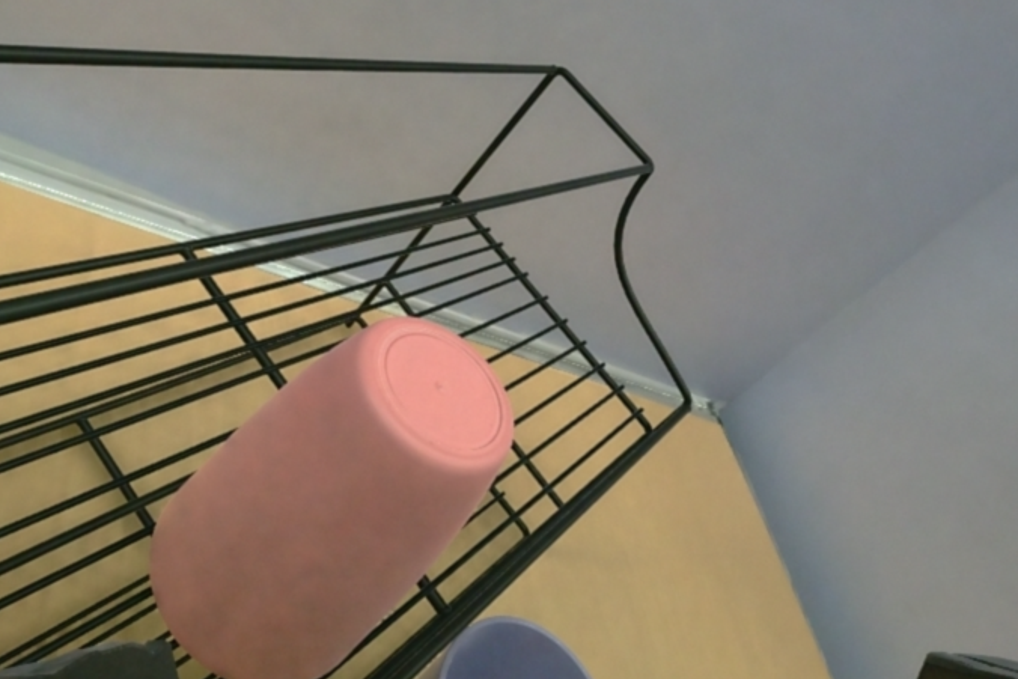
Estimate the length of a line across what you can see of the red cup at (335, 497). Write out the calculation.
Actual size ~ 12.2 cm
Edges: (183, 650), (480, 353)
Size in pixels = sqrt((480 - 183)**2 + (650 - 353)**2) = 420 px
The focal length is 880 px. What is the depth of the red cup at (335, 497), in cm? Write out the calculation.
Depth = focal length * actual size / size in pixels = 880 * 12.2 / 420 = 25.6 cm
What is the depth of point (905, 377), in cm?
78.4
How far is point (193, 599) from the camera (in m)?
0.25
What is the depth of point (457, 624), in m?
0.29
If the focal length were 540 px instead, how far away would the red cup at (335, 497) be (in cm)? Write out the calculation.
Depth = focal length * actual size / size in pixels = 540 * 12.2 / 420 = 15.7 cm
